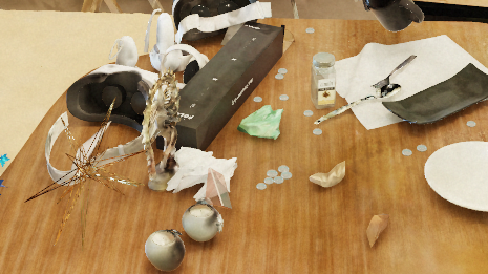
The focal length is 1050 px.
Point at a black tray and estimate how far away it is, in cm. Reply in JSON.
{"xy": [426, 105], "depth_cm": 212.6}
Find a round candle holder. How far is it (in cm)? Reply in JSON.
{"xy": [169, 256], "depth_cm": 168.4}
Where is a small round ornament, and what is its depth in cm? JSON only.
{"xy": [206, 224], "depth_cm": 174.2}
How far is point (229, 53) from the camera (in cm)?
215.7
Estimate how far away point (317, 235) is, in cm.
180.3
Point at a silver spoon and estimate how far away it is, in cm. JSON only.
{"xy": [382, 92], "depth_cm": 217.0}
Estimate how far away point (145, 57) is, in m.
2.270
